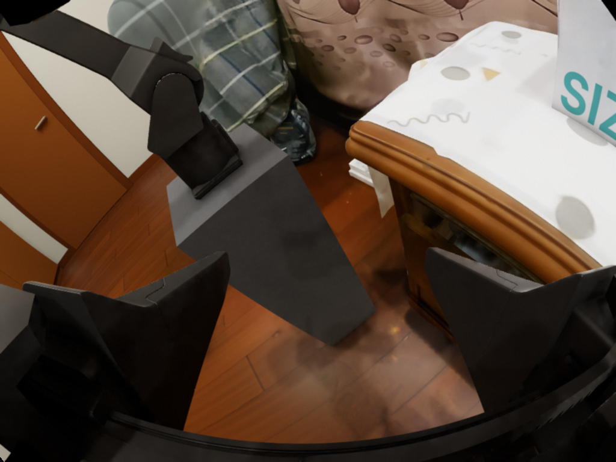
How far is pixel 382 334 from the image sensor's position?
564 mm

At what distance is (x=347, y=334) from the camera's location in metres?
0.59

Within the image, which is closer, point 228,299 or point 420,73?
point 420,73

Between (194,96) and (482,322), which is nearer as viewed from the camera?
(482,322)

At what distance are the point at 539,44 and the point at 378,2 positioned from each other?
370 millimetres

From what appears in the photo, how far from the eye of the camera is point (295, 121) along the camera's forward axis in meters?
0.89

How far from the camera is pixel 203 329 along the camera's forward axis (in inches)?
3.19

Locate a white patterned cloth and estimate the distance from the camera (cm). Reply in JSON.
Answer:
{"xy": [528, 139], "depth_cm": 14.1}

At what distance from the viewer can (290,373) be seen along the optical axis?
0.59 m

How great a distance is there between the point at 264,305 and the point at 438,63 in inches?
15.21

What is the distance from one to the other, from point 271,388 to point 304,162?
814mm

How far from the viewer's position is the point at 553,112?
140mm

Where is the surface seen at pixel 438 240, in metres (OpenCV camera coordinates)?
(0.127, 0.009, 0.233)

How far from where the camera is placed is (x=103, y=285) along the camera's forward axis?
1.22 m

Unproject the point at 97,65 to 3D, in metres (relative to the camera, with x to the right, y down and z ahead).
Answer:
(-0.180, -0.141, 0.141)

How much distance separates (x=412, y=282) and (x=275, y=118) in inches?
26.87

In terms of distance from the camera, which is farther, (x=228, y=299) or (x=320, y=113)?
(x=320, y=113)

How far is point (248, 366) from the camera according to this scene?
2.104 feet
